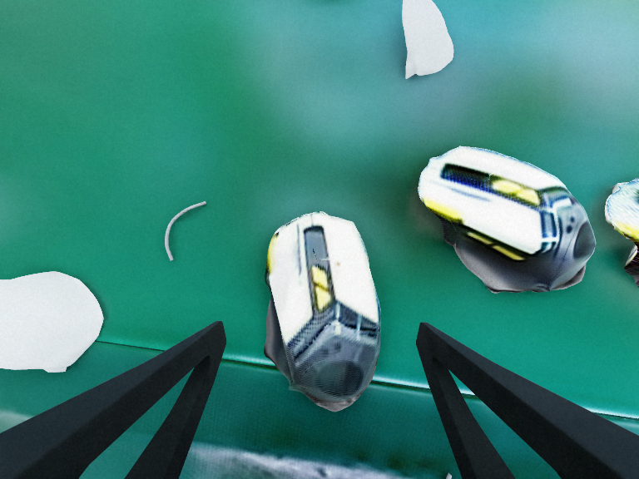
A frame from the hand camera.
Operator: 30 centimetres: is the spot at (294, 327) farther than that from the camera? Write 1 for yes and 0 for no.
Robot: 0
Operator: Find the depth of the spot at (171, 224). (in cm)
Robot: 15.8 centimetres
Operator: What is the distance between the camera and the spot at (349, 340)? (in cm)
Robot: 11.3 centimetres
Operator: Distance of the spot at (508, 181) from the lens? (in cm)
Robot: 13.0 centimetres
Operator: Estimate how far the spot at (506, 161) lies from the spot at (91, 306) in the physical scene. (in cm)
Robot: 29.6 centimetres
